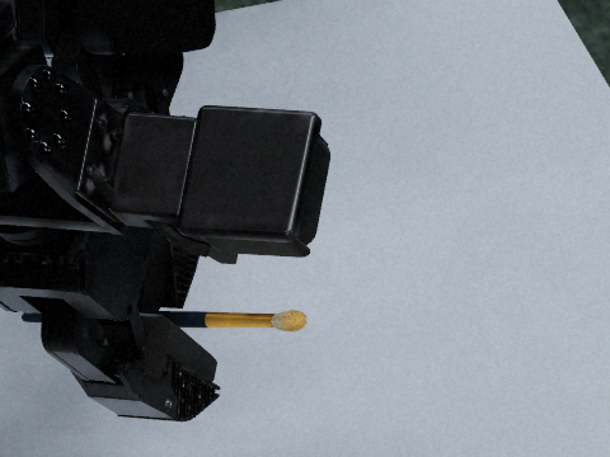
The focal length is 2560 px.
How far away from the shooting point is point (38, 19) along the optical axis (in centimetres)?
115.5

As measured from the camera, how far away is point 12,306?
1.019 meters

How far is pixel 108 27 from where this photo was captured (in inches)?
44.63

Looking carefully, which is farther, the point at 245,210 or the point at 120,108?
the point at 120,108

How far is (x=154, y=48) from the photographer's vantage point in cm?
115.9

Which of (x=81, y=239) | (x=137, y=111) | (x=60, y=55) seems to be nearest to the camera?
(x=81, y=239)

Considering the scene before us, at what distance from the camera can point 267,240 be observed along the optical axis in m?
0.915

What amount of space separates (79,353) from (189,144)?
12.5cm

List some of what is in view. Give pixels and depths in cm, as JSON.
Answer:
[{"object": "makeup brush", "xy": [245, 320], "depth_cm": 114.9}]

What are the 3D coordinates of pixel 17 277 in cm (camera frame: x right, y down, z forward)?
(-11.2, 1.9, 99.0)

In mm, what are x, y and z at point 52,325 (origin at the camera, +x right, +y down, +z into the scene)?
(-100, 39, 1014)

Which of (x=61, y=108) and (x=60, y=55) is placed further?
(x=60, y=55)

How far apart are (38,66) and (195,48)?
294 mm

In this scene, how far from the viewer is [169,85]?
47.20 inches

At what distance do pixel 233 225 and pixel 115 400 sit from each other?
171 millimetres

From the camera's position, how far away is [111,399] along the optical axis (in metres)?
1.058

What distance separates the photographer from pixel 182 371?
1.084 metres

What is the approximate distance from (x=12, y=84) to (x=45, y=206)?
8.1 centimetres
